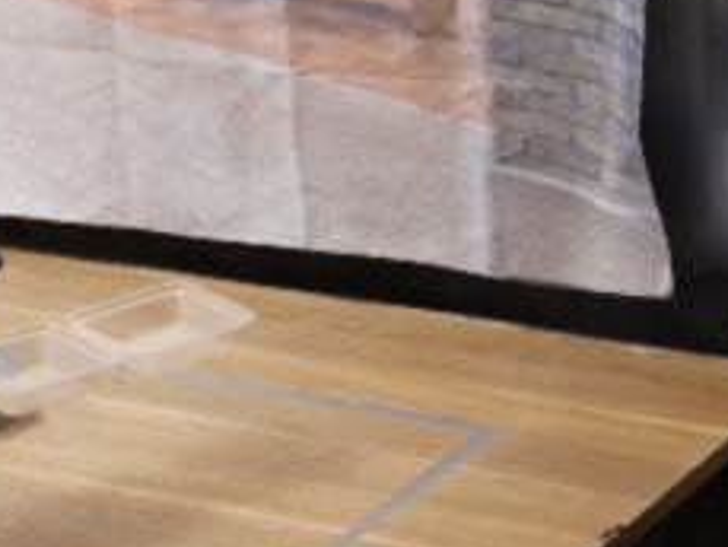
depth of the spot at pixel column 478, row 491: 4.44m.
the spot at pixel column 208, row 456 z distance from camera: 4.56m.
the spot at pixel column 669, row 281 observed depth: 4.64m.
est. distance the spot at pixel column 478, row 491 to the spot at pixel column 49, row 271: 0.79m.
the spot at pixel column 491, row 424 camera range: 4.58m.
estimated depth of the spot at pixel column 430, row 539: 4.34m.
